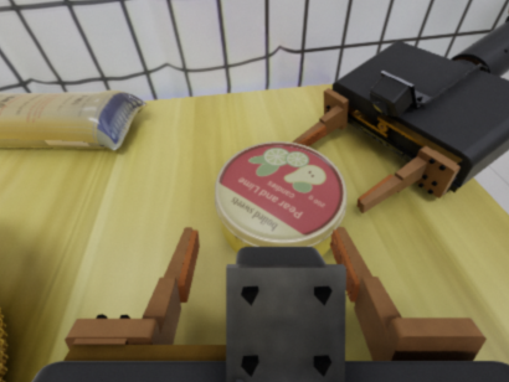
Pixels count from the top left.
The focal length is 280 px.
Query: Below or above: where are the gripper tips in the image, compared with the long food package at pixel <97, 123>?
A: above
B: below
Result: B
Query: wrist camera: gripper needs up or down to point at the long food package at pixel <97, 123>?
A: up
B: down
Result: A
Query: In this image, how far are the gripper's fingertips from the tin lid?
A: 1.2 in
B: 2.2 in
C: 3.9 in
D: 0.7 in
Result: B
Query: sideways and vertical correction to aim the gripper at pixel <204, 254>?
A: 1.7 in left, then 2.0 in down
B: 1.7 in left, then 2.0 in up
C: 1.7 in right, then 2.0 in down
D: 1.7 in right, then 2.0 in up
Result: A
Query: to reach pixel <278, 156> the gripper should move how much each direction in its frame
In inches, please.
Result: 0.6 in right, then 0.3 in up, then 3.4 in forward
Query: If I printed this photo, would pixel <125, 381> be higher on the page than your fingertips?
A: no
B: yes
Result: A
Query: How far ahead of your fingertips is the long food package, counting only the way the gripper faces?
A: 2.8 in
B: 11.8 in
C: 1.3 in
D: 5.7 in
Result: D
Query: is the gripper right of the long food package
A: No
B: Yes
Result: B
